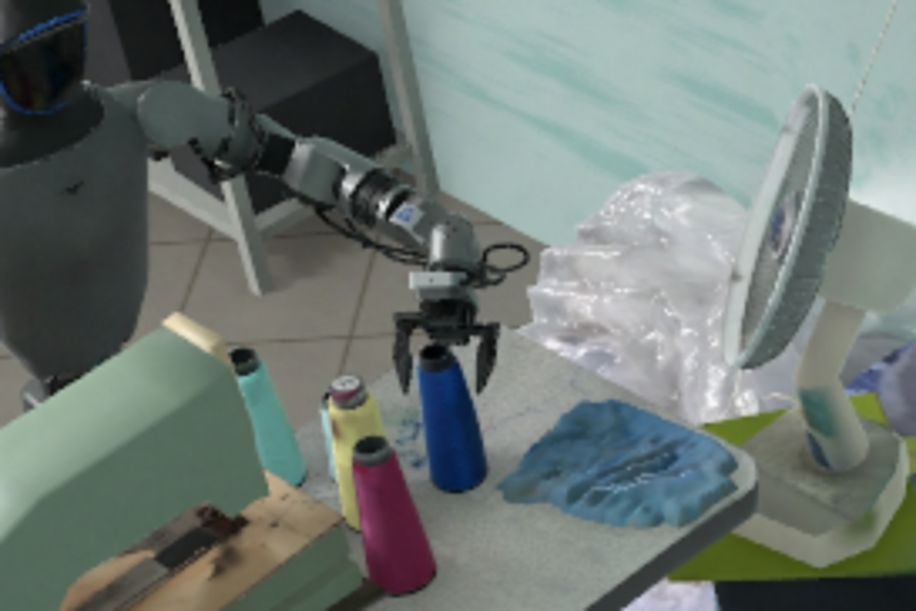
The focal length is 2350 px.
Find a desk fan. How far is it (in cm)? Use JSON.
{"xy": [790, 236], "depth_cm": 252.1}
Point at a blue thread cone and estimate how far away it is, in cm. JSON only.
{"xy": [444, 407], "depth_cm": 245.1}
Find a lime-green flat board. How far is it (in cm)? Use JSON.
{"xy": [904, 545], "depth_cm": 269.4}
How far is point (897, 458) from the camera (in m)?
2.734
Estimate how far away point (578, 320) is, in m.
3.485
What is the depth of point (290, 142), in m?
2.550
